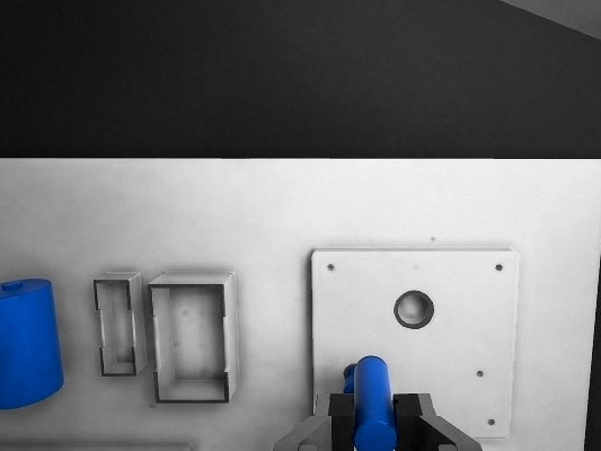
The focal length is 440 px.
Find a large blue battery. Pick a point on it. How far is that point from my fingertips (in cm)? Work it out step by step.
Where the fingertips would meet: pixel (373, 407), depth ≈ 18.0 cm
Large blue battery: pixel (27, 362), depth ≈ 22.4 cm
Ahead = object depth − fingertip depth = 22.4 − 18.0 = 4.4 cm
Right of the fingertips ≈ -17.3 cm
Down from the fingertips ≈ -0.3 cm
Distance = √(ahead² + right² + down²) = √(4.4² + (-17.3)² + (-0.3)²) = 17.9 cm
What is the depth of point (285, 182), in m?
0.239
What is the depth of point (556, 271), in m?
0.247
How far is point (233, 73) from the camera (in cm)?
23.7
